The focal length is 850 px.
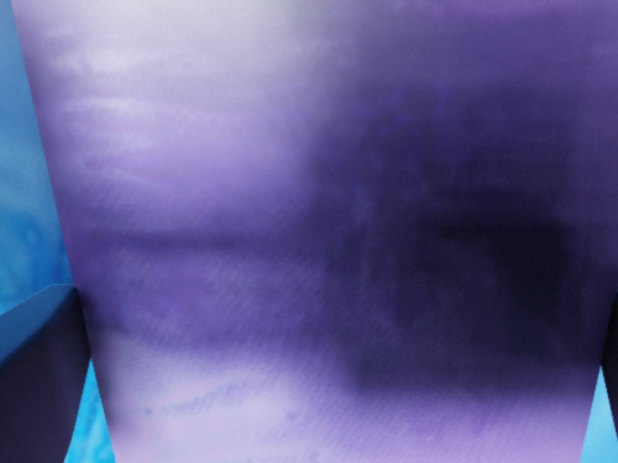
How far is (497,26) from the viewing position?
0.300 feet

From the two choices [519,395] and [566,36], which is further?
[519,395]

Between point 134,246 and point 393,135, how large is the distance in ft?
0.119

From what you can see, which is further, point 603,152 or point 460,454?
point 460,454

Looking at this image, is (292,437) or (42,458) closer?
(42,458)

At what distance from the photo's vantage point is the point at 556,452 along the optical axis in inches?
4.86

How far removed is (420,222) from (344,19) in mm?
27

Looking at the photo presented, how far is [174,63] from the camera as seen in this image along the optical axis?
0.315 feet

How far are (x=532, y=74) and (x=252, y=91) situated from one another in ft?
0.103

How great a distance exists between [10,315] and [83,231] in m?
0.014

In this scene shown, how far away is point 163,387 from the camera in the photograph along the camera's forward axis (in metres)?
0.121

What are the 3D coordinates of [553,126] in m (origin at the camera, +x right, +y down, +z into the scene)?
(0.028, -0.012, 0.097)

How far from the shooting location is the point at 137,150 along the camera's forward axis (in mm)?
102

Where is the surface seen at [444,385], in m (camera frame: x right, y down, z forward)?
(0.019, 0.022, 0.118)

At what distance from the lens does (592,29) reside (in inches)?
3.58

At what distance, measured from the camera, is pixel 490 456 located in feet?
0.408

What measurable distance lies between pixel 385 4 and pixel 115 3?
2.9cm

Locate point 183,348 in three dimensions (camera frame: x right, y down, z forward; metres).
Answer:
(-0.017, 0.016, 0.118)

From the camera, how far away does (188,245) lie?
10.9cm

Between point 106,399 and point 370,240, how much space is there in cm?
4.6

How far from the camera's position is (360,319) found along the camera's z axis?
4.45 inches
